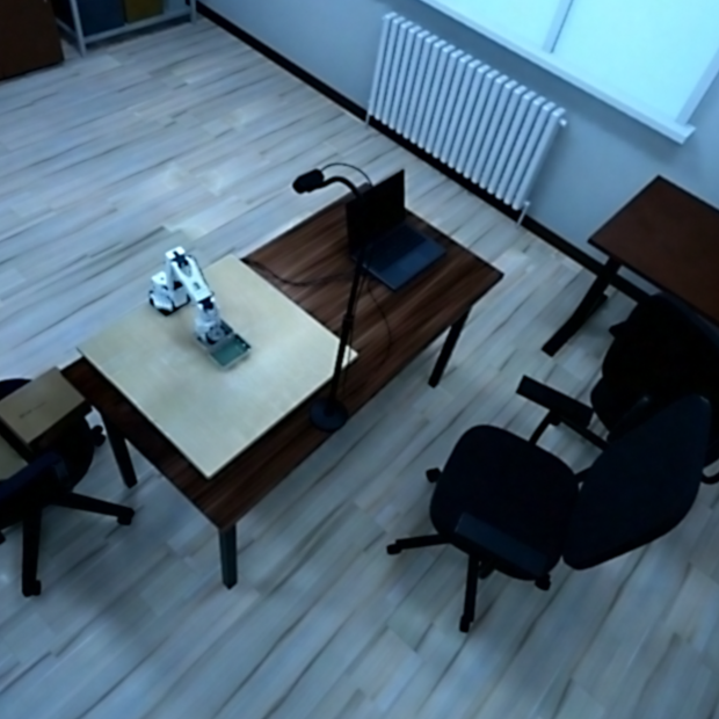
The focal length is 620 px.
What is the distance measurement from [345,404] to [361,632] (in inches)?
35.48

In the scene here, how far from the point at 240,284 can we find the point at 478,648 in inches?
60.90

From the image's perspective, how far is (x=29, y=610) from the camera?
6.979 feet

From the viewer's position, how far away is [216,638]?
2160 mm

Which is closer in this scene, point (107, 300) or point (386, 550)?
point (386, 550)

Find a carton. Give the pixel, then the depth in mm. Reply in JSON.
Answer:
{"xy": [41, 400], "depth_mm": 1981}

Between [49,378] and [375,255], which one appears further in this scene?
[375,255]

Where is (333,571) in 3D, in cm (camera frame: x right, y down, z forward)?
(-9.8, 79.2, 235.4)

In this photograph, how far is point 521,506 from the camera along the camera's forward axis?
2092mm

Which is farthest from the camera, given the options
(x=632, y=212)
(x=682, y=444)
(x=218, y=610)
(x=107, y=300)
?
(x=107, y=300)

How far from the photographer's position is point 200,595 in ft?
7.330

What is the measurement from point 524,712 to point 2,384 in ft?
6.857

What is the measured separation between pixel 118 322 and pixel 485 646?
1697 millimetres

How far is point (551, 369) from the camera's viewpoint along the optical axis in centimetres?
310.4

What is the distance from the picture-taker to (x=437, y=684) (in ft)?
7.134

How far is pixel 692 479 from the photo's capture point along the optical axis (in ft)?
4.901

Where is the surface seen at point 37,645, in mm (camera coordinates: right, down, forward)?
(-1055, 936, 2070)

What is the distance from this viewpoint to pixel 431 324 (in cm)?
215.5

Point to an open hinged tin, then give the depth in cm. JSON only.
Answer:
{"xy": [229, 349], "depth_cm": 193.6}
